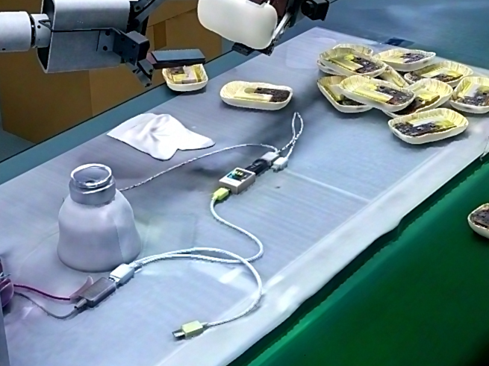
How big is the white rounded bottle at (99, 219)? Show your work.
True size ≈ 11.0 cm
Endpoints: (99, 163), (99, 272)
Size in pixels = 272 − 163 = 109 px
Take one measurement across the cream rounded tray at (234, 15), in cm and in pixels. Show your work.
True size ≈ 9.4 cm
Endpoints: (199, 0), (273, 32)
Size in pixels = √((273 − 199)² + (32 − 0)²) = 81 px
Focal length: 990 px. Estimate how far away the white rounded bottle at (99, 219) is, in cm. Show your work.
Depth = focal length × true size / size in pixels = 990 × 11.0 / 109 = 99.9 cm
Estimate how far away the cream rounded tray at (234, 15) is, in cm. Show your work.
Depth = focal length × true size / size in pixels = 990 × 9.4 / 81 = 114.9 cm
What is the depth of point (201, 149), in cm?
124.4
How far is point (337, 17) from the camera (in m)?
1.67
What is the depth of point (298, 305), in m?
0.94
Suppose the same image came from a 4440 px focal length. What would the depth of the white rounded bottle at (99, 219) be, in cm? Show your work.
Depth = focal length × true size / size in pixels = 4440 × 11.0 / 109 = 448.1 cm
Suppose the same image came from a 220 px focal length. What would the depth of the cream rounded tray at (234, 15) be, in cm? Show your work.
Depth = focal length × true size / size in pixels = 220 × 9.4 / 81 = 25.5 cm
